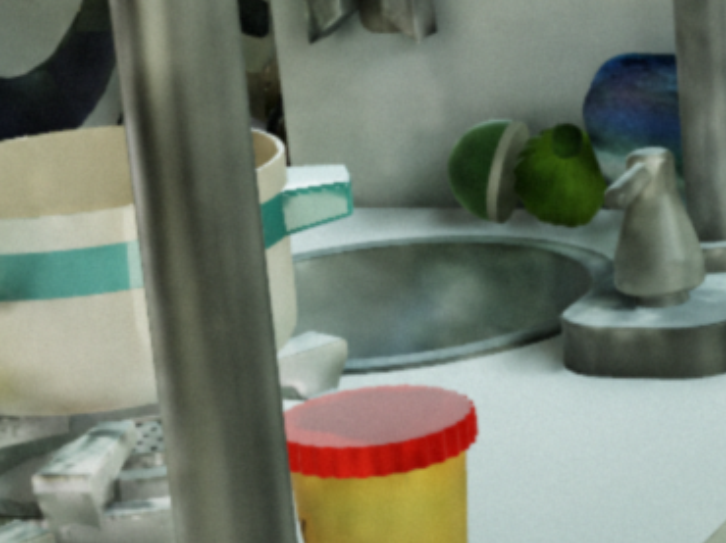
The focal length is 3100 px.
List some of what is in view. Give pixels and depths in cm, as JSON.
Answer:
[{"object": "green toy vegetable", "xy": [570, 171], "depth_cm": 111.8}]

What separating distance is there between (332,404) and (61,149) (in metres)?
0.24

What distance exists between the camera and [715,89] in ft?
3.23

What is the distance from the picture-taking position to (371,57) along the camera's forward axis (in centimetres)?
118.2

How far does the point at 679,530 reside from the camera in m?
0.81

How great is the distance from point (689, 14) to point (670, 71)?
0.10 metres

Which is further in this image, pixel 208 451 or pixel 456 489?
pixel 456 489

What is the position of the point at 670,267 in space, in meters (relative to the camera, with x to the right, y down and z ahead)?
(0.094, -0.001, 0.950)

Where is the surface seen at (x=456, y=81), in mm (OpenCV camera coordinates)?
(35, -72, 1169)

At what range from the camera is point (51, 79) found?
1294mm

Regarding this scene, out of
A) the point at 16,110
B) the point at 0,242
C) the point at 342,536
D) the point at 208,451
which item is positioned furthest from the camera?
the point at 16,110

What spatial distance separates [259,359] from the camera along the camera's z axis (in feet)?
2.06

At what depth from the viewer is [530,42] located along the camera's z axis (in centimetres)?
115.1

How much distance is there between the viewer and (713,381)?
935 mm

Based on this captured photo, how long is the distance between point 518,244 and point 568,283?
0.105ft

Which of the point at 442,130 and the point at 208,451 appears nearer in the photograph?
the point at 208,451

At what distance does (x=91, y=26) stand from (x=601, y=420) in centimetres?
46.1

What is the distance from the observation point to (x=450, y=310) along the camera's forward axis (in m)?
1.13
